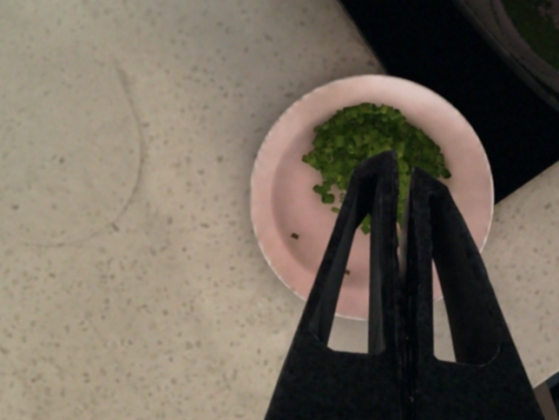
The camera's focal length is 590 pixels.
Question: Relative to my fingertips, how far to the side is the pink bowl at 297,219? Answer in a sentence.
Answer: The side-to-side move that centers the gripper on the pink bowl at 297,219 is 38 mm left.

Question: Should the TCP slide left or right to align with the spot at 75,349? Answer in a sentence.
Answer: The side of the gripper that the spot at 75,349 is on is the left.

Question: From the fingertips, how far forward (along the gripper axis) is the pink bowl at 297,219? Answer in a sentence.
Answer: Depth-wise, along the approach, the pink bowl at 297,219 lies in front of the fingers by 142 mm.

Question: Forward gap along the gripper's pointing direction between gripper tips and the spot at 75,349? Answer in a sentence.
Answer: Moving straight along its axis, the tool tip reaches the level of the spot at 75,349 after 79 mm.

